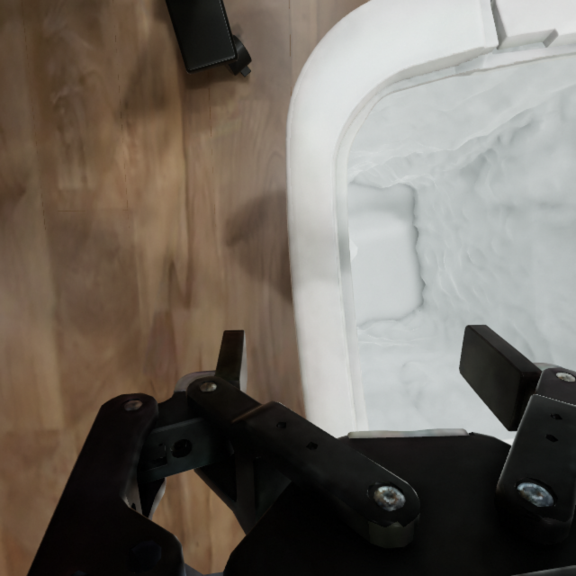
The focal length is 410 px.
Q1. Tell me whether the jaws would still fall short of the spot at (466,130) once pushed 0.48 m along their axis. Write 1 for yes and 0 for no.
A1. 0

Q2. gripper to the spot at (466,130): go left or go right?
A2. right

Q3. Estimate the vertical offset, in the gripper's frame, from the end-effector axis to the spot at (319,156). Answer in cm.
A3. up 7 cm

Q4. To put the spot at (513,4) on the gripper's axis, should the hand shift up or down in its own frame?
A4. up

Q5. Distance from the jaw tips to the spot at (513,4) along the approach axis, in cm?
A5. 8 cm

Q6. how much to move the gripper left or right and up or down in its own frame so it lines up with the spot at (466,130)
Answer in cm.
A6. right 16 cm, then up 9 cm

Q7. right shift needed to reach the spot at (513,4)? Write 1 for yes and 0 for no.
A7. 1

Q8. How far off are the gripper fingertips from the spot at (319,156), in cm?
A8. 10 cm

